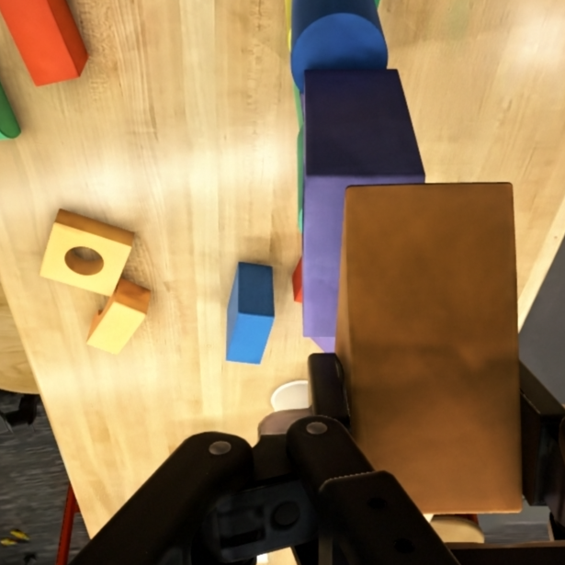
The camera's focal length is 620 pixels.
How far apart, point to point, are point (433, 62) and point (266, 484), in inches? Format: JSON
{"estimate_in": 18.9}
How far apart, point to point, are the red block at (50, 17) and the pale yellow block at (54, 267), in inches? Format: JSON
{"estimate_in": 10.1}
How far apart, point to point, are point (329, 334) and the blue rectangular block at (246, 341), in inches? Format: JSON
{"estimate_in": 15.7}
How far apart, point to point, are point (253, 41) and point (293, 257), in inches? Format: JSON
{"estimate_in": 9.2}
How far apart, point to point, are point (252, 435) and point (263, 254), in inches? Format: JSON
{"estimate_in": 13.3}
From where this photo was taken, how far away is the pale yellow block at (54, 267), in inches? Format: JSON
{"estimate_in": 24.5}
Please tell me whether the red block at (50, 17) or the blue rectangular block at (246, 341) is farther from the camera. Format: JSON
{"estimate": "blue rectangular block"}
